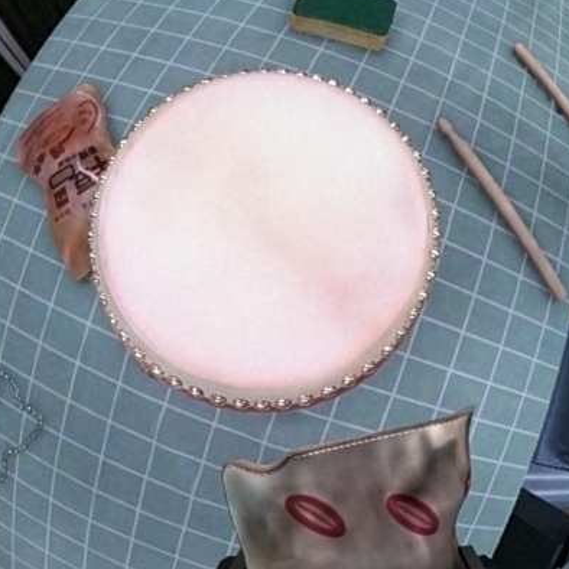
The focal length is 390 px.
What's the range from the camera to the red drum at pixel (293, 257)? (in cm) Approx. 20.9cm.
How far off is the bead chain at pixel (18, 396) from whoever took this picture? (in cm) Approx. 31.8cm.
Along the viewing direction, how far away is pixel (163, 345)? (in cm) Approx. 20.0cm.
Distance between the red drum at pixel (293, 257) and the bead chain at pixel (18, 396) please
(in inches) Approx. 12.7in.
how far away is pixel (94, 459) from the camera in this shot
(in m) Approx. 0.322m.
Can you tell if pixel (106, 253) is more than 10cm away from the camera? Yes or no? Yes.
